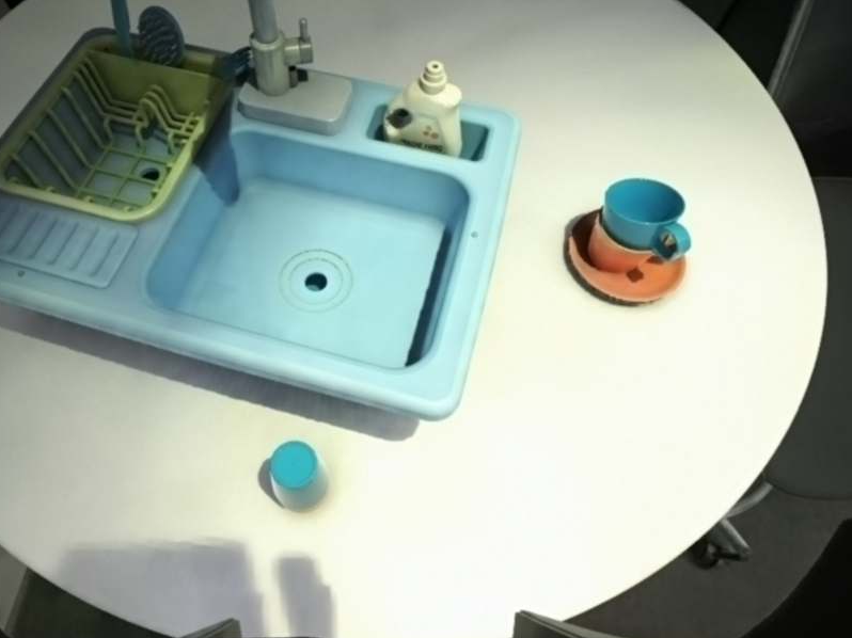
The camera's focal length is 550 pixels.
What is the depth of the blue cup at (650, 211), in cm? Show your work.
Real span ≈ 6.0 cm
Edges: (637, 250), (660, 182)
Span in the image = √((660 − 637)² + (250 − 182)²) = 72 px
Depth = focal length × real span ÷ span in the image = 550 × 6.0 ÷ 72 = 45.8 cm
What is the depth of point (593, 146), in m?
0.55
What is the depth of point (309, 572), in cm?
38.0
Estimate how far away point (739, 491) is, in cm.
40.2
